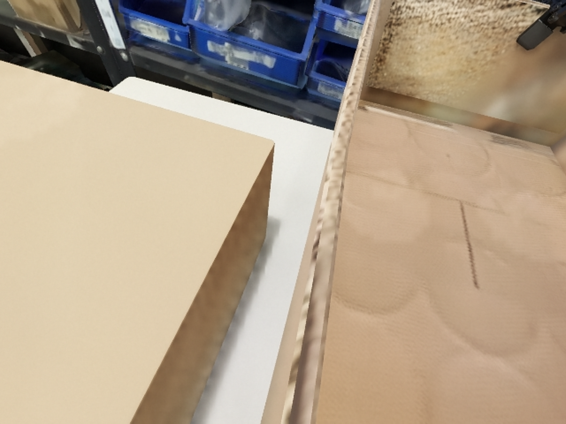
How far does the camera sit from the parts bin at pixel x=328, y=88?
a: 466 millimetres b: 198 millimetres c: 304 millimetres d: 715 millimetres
a
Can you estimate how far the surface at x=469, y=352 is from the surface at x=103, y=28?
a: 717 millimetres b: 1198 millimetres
a
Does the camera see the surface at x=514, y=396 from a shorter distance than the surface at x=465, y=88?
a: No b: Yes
b
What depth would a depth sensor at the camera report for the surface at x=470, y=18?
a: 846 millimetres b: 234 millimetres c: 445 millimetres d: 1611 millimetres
b
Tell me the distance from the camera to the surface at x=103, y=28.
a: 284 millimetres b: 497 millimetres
b
